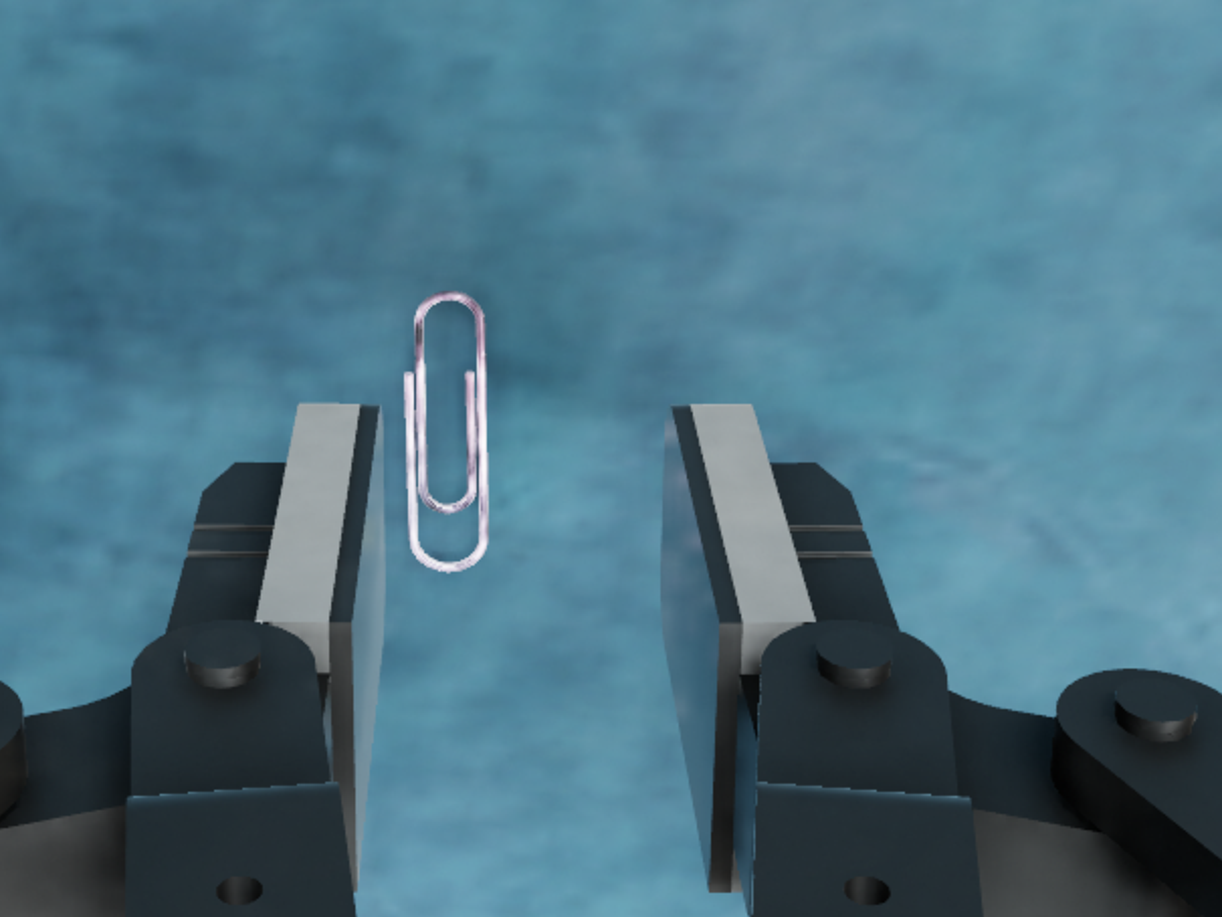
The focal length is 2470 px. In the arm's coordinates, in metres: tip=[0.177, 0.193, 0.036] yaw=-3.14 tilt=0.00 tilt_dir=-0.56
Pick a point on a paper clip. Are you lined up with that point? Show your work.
Paper clip: pixel (471, 406)
Where the gripper would land: (519, 389)
Gap right in the picture ≈ -0.004 m
Gap up in the picture ≈ -0.001 m
Picture right, in the arm's axes = (cos(yaw), sin(yaw)) = (cos(-3.14), sin(-3.14)) = (-1.000, -0.002)
Picture up, in the arm's axes = (-sin(yaw), cos(yaw)) = (0.002, -1.000)
Move = gap right * picture right + gap up * picture up = -0.004 * (-1.000, -0.002) + (-0.001) * (0.002, -1.000) = (0.004, 0.001) m
Target = tip + move = (0.177, 0.193) + (0.004, 0.001) = (0.181, 0.194) m
Distance to move = sqrt(0.004^2 + 0.001^2) = 0.004 m
Lined up (within 0.02 m)? 0.004 < 0.02, so yes
